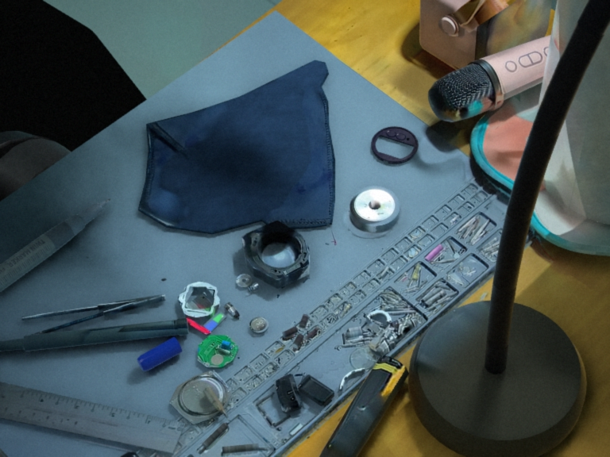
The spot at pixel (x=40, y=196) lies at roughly 0.931 m from the camera.
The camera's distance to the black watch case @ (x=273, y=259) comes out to 0.887 m.
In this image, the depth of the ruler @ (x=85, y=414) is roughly 0.821 m.
